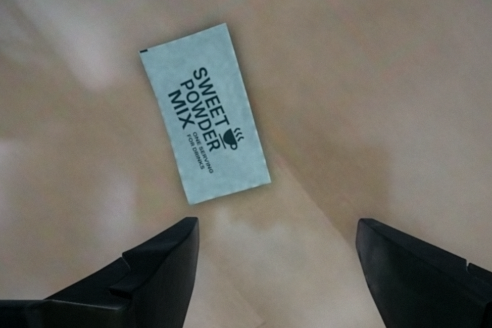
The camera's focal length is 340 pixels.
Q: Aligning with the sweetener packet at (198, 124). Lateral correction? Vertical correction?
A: 3.0cm left / 3.0cm up
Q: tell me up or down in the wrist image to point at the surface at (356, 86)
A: Up
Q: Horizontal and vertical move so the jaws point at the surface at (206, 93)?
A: 2.6cm left / 4.1cm up
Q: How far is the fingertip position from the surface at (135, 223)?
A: Around 6.2cm
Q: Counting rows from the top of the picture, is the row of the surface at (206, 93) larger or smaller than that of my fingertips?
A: Smaller
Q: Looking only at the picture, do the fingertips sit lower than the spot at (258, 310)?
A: No
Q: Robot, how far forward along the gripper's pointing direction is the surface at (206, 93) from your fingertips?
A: Around 2.9cm
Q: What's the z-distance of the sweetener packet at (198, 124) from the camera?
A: Around 12.6cm
